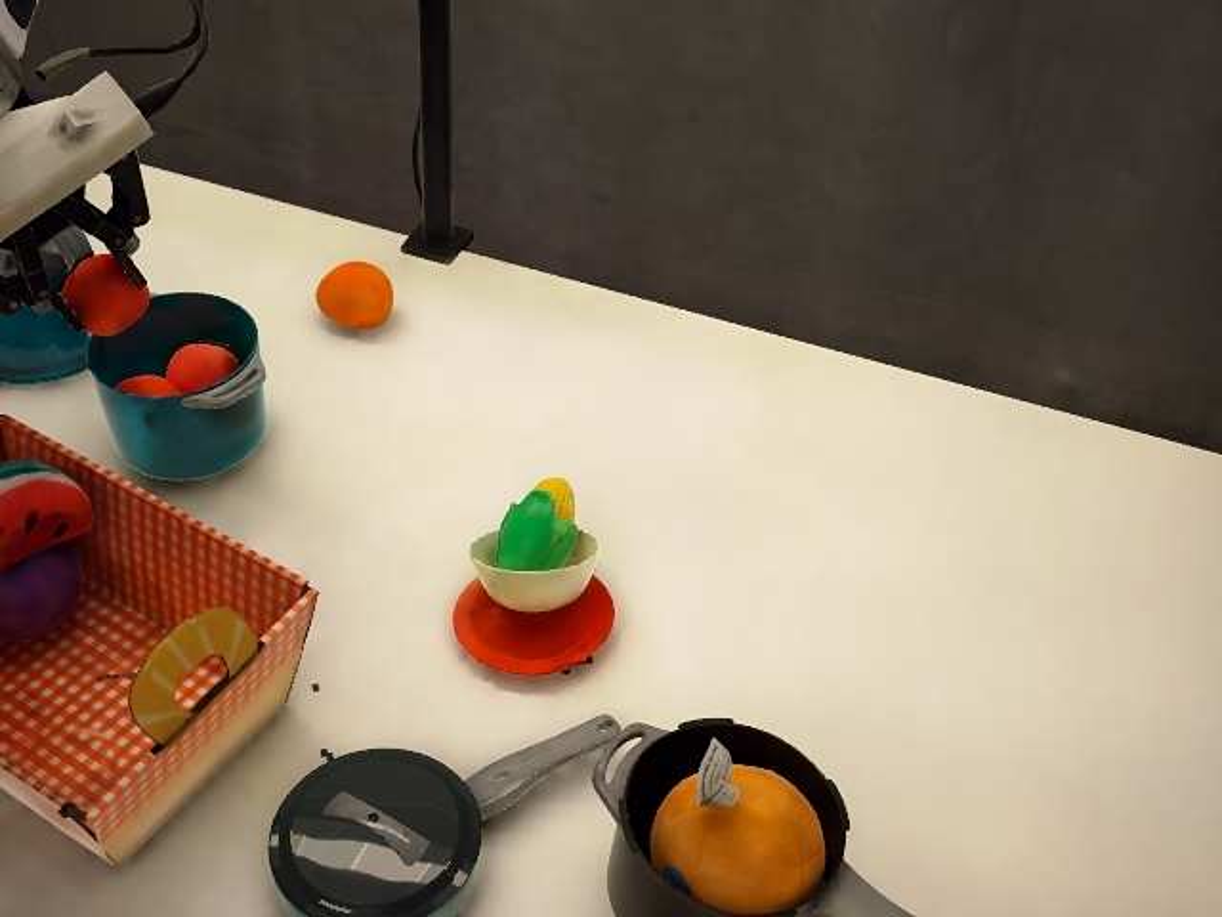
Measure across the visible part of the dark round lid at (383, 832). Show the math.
True size ≈ 11.4 cm
Endpoints: (269, 832), (483, 832)
Apparent size = 483 - 269 = 214 px
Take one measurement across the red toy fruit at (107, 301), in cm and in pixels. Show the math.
True size ≈ 5.3 cm
Endpoints: (69, 267), (133, 324)
Apparent size = √((133 - 69)² + (324 - 267)²) = 86 px
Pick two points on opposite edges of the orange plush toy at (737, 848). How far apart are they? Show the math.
True size ≈ 7.2 cm
Endpoints: (705, 903), (780, 777)
Apparent size = √((780 - 705)² + (903 - 777)²) = 147 px
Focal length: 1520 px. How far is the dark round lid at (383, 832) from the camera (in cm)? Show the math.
Depth = focal length · true size / apparent size = 1520 · 11.4 / 214 = 81.0 cm
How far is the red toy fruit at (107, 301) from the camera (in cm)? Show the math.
Depth = focal length · true size / apparent size = 1520 · 5.3 / 86 = 93.7 cm
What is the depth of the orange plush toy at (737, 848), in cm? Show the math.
Depth = focal length · true size / apparent size = 1520 · 7.2 / 147 = 74.4 cm
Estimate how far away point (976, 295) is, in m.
1.720
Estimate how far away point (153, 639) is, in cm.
93.2
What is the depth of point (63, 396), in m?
1.107
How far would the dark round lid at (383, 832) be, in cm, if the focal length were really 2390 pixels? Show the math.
Depth = focal length · true size / apparent size = 2390 · 11.4 / 214 = 127.3 cm
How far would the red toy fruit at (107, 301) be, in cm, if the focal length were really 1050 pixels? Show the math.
Depth = focal length · true size / apparent size = 1050 · 5.3 / 86 = 64.7 cm
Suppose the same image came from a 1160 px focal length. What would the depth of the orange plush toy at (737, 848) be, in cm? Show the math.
Depth = focal length · true size / apparent size = 1160 · 7.2 / 147 = 56.8 cm
